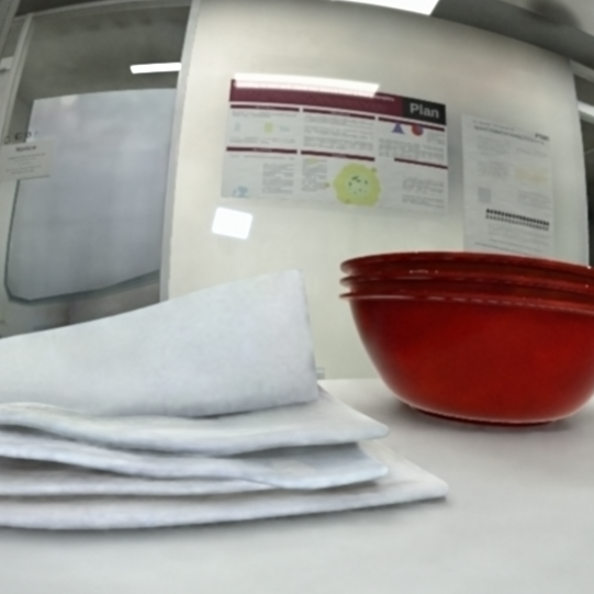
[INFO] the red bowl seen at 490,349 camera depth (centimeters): 15.8
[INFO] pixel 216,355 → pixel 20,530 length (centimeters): 7.5
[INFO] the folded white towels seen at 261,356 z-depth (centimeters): 13.4
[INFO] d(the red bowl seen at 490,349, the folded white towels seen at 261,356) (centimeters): 8.7
